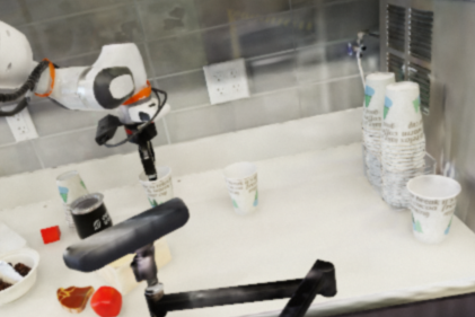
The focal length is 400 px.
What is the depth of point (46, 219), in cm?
118.8
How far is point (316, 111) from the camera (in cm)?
120.7
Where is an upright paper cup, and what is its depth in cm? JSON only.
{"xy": [429, 208], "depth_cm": 74.6}
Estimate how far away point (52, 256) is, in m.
1.009
